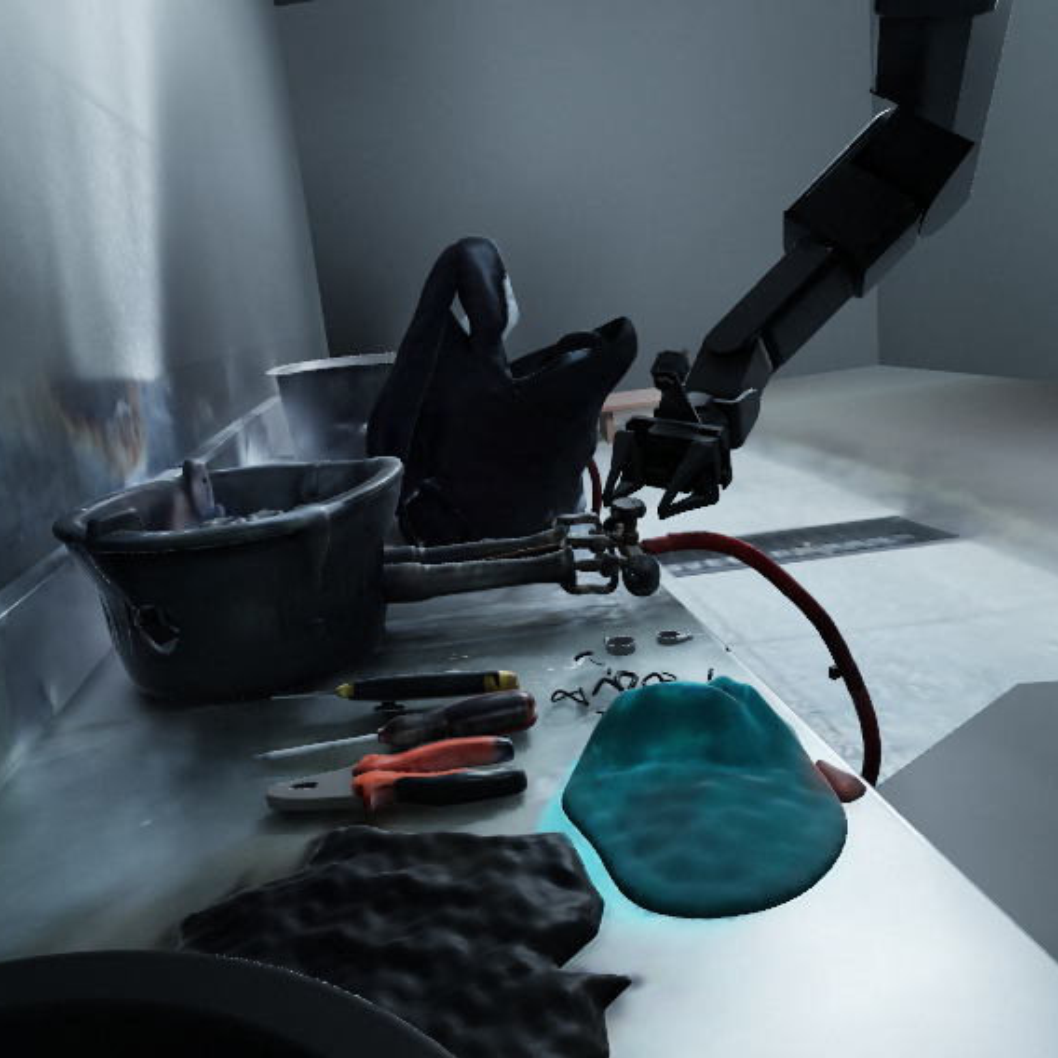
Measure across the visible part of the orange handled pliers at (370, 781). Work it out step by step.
Real size ≈ 13.6 cm
Edges: (266, 795), (474, 769)
Size in the image = sqrt((474 - 266)^2 + (795 - 769)^2) = 210 px
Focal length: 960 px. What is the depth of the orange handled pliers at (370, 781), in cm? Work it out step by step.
Depth = focal length * real size / size in the image = 960 * 13.6 / 210 = 62.2 cm
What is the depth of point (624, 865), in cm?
50.5
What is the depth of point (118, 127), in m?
1.516
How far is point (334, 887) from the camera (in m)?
0.513
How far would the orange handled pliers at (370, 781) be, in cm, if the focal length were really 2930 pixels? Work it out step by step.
Depth = focal length * real size / size in the image = 2930 * 13.6 / 210 = 189.8 cm
